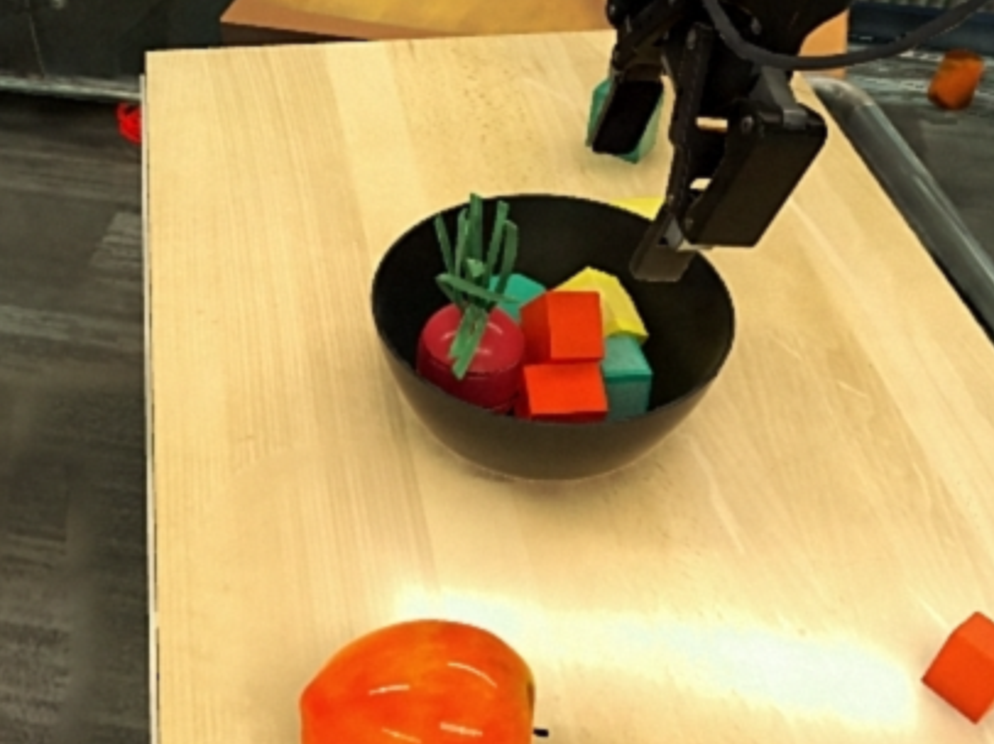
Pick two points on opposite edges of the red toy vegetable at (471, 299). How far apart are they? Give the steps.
Real span ≈ 7.3 cm
Opposite edges: (467, 208), (475, 371)
Apparent span = √((475 - 467)² + (371 - 208)²) = 163 px
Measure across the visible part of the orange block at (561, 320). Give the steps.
Real span ≈ 3.4 cm
Opposite edges: (561, 291), (561, 364)
Apparent span = 364 - 291 = 73 px
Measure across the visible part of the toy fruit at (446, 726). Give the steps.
Real span ≈ 8.3 cm
Opposite edges: (301, 726), (533, 726)
Apparent span = 533 - 301 = 232 px
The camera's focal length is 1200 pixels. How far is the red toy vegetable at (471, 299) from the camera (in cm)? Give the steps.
Depth = focal length × real span / apparent span = 1200 × 7.3 / 163 = 53.7 cm
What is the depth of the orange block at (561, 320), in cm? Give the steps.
Depth = focal length × real span / apparent span = 1200 × 3.4 / 73 = 55.9 cm
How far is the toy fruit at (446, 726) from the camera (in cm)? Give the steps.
Depth = focal length × real span / apparent span = 1200 × 8.3 / 232 = 42.9 cm
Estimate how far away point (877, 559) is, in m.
0.55
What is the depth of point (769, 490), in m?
0.58
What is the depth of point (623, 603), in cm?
53.0
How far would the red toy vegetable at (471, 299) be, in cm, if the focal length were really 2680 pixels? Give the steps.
Depth = focal length × real span / apparent span = 2680 × 7.3 / 163 = 120.0 cm
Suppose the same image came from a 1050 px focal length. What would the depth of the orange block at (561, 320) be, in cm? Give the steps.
Depth = focal length × real span / apparent span = 1050 × 3.4 / 73 = 48.9 cm
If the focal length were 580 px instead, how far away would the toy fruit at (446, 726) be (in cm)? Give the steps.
Depth = focal length × real span / apparent span = 580 × 8.3 / 232 = 20.8 cm
